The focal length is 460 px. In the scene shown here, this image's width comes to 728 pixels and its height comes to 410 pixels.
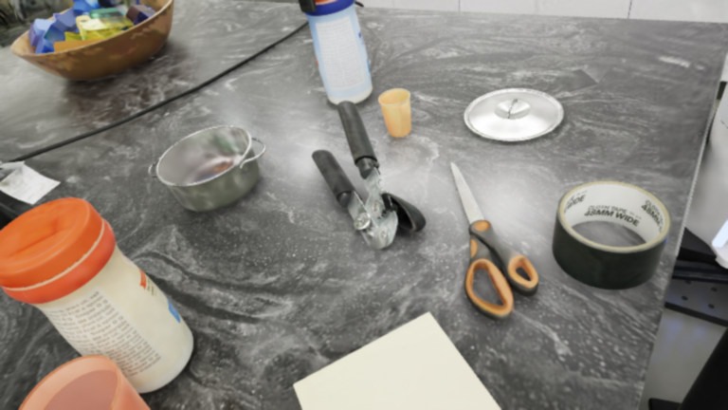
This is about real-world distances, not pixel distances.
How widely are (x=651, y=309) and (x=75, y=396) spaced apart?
45.7cm

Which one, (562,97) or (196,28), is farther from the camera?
(196,28)

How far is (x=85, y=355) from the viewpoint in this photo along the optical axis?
1.174 ft

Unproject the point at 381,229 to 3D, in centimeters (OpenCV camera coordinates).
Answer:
(1.8, 2.4, 46.5)

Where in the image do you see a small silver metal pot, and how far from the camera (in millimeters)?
(194, 178), 633 millimeters

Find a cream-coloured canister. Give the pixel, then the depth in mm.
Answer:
[154, 347], 377 mm

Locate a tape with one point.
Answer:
[609, 202]

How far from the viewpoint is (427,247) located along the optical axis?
18.32 inches

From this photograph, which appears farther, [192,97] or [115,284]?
[192,97]

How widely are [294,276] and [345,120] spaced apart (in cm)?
18.8

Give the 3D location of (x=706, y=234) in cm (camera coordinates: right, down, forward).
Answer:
(39.5, 3.4, 53.0)

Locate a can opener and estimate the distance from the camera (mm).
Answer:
[384,218], 467 mm

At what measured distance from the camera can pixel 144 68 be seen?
977 mm

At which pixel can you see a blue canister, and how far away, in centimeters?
(348,82), 66.9 centimeters

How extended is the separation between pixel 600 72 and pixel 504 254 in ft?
1.21

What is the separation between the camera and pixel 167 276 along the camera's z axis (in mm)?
507

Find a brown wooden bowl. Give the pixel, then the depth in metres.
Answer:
[78, 66], 0.919 metres

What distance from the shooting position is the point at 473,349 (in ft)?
1.23

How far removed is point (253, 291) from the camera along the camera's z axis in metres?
0.47

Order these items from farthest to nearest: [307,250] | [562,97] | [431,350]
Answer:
[562,97]
[307,250]
[431,350]

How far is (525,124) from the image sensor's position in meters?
0.57

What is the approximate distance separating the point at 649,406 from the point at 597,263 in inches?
8.01

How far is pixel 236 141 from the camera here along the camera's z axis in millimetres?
626
